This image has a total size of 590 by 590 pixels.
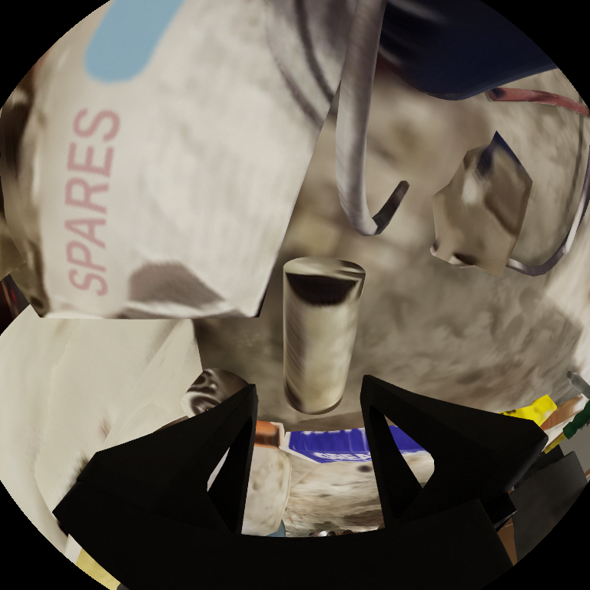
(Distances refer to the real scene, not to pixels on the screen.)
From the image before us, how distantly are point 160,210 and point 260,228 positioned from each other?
1.15 inches

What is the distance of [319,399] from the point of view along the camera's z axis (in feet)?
0.333

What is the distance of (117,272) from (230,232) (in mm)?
39

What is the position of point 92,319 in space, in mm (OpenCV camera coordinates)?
(-104, 13, 92)

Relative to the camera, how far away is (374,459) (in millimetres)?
75

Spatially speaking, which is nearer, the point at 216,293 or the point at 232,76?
the point at 232,76

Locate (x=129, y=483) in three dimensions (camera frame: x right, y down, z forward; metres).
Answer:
(-0.027, 0.030, 0.023)

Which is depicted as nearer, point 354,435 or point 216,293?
point 216,293

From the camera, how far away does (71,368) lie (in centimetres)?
7.0

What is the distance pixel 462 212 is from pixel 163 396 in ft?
0.561

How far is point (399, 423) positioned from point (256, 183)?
81mm

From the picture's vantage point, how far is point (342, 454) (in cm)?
13.4

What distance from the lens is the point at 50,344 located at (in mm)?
72

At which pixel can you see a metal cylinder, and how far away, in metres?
(319, 357), 0.090 metres

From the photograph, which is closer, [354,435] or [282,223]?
[282,223]

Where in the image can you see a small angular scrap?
(466,229)

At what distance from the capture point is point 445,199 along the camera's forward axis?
2.92 inches

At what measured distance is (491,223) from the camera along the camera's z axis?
67 mm

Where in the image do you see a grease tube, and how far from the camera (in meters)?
(297, 442), 0.147 meters

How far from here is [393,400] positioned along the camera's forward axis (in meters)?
0.066
